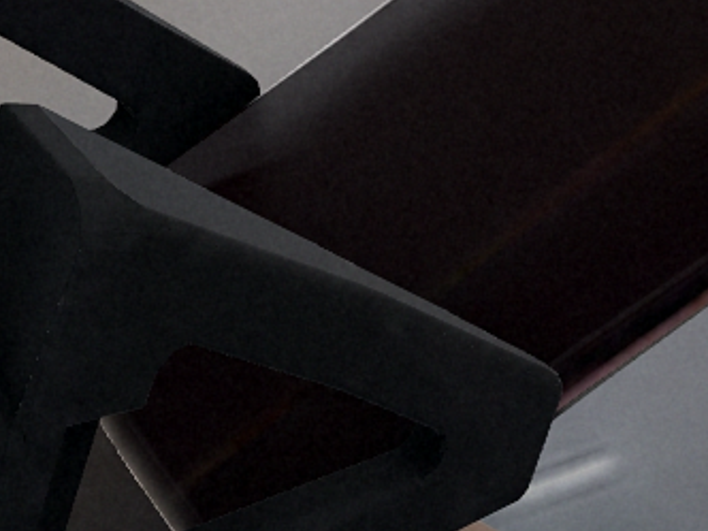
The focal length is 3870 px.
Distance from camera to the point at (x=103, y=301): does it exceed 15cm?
Yes
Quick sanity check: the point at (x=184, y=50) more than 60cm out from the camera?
No
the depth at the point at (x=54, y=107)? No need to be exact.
55cm
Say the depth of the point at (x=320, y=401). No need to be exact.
40cm
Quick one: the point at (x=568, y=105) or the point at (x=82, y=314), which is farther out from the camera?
The point at (x=568, y=105)
